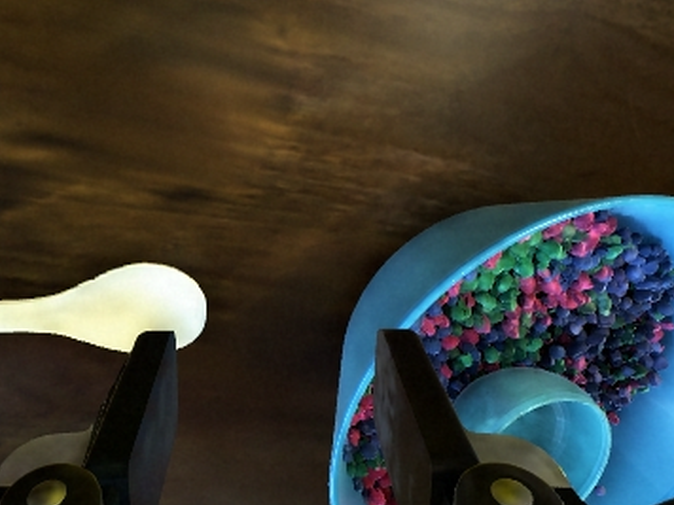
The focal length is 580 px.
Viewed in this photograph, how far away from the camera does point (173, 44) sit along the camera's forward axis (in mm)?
173

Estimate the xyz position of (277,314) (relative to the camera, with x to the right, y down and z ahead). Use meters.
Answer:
(-0.026, 0.025, 0.234)

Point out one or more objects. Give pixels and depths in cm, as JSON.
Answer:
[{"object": "white spoon", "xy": [116, 305], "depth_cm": 20.3}]

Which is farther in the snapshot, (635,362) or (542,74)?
(635,362)

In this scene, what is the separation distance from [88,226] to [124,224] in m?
0.01

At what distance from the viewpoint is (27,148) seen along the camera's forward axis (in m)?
0.17

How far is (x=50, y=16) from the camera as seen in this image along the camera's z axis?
0.514 ft

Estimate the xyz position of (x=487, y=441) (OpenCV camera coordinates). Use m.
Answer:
(0.021, 0.027, 0.088)

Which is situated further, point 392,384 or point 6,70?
point 6,70

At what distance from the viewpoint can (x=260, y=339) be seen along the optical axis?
0.24m

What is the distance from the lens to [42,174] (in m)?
0.18

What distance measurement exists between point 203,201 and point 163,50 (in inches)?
2.12

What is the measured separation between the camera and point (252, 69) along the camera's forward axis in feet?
0.61

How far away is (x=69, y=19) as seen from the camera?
15.9 cm

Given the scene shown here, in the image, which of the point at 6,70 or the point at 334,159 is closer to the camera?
the point at 6,70

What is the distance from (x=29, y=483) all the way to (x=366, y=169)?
0.17 m

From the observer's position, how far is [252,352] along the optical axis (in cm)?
23.8

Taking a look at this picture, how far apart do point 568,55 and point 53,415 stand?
0.24m
